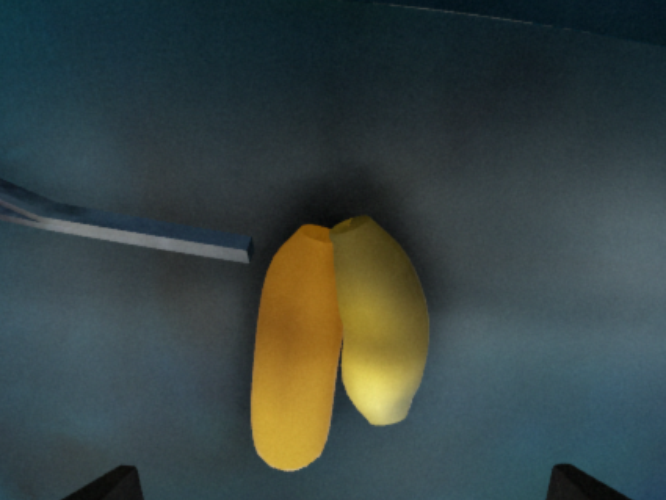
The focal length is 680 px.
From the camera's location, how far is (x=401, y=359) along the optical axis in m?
0.14

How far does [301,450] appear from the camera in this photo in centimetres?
15.1

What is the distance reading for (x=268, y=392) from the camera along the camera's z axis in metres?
0.15

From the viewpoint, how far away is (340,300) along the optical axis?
13.8cm

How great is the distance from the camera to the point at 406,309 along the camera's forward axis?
13.7cm

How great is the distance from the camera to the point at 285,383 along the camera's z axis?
14.3cm

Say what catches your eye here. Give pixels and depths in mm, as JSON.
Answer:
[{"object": "dark grey tweezers", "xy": [55, 215], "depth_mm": 141}]

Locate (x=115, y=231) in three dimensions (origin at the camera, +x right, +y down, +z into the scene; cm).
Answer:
(-4.7, -0.4, 14.1)

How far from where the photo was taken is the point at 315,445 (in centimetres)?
15.3

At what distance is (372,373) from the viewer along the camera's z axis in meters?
0.14
